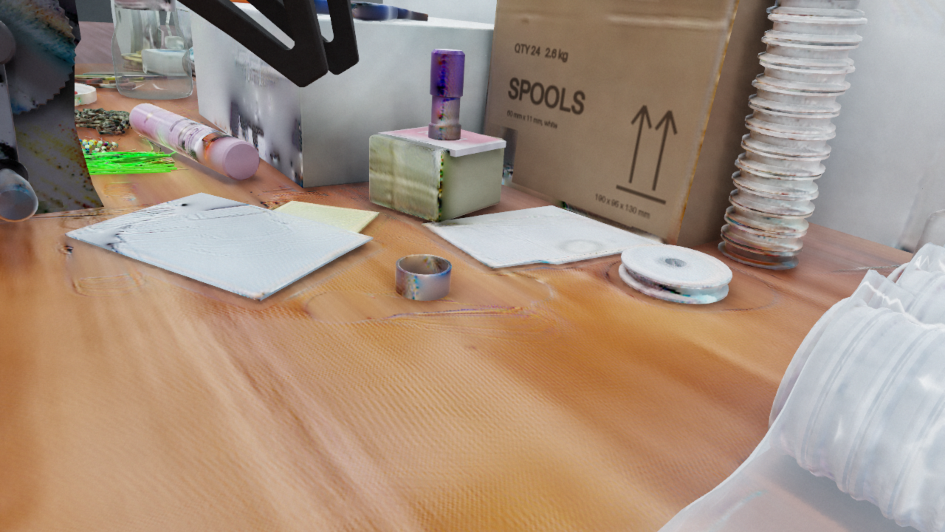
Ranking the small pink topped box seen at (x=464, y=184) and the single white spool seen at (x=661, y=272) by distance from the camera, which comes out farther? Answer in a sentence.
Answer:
The small pink topped box, it's more distant.
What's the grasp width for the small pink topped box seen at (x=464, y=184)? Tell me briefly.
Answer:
Somewhere near 2 inches.
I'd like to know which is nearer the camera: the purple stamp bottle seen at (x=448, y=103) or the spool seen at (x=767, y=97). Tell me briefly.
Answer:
Should be the spool.
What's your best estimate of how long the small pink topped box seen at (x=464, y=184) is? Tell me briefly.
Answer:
Roughly 4 inches.
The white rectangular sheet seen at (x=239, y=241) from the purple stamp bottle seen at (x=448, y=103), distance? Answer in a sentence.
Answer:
My estimate is 6 inches.
